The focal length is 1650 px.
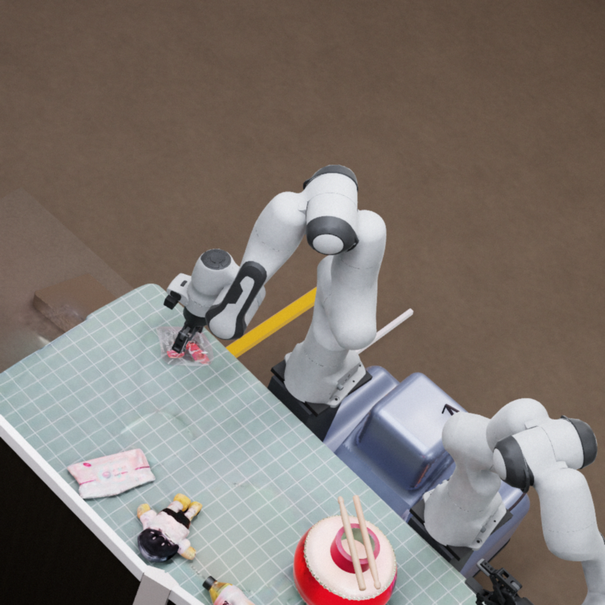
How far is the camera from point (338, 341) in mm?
3825

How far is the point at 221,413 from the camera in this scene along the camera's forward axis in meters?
4.023

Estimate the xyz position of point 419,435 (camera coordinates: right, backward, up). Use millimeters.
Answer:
(292, -4097, -331)

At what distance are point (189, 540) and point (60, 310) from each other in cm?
135.2

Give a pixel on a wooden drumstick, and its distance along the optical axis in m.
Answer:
[352,547], 3.651 m

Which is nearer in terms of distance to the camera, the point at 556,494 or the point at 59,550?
the point at 59,550

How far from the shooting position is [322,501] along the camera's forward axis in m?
3.938

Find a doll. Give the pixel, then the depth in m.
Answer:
(157, 545), 3.705 m

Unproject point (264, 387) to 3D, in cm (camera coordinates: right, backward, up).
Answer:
(-9.5, -410.4, -21.3)

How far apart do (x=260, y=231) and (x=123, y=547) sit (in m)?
1.255

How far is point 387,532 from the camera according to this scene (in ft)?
12.898

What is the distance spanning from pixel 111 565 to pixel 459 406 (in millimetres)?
1731

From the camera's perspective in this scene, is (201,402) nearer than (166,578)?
No

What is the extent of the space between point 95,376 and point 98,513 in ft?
1.250

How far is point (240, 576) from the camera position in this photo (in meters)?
3.757

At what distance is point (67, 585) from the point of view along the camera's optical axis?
2.761 m

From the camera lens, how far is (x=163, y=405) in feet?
13.105

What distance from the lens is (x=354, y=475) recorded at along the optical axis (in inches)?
157.83

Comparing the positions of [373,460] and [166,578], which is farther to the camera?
[373,460]
